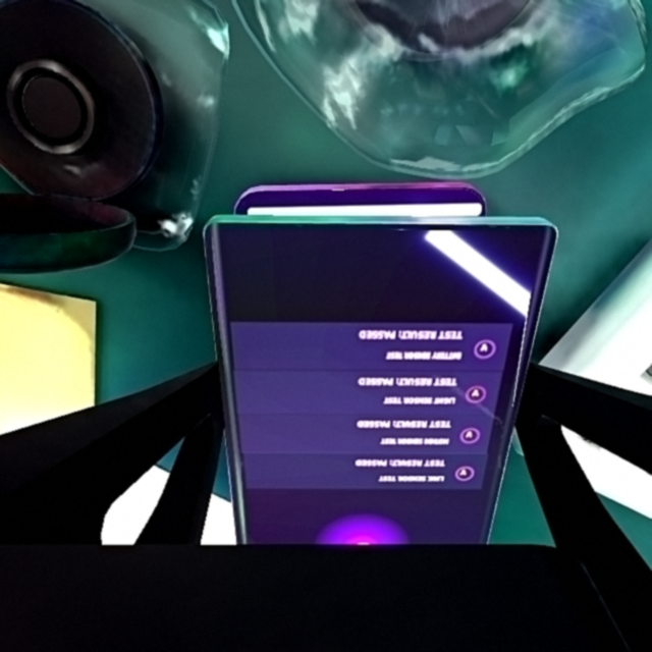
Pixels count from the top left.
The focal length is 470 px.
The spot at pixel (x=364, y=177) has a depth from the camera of 16.1 cm.
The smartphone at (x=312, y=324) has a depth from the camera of 10.5 cm.
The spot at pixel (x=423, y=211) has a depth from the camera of 13.7 cm.
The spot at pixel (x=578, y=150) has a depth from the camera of 15.8 cm.
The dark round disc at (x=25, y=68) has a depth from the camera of 12.6 cm.
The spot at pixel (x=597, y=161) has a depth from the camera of 15.9 cm.
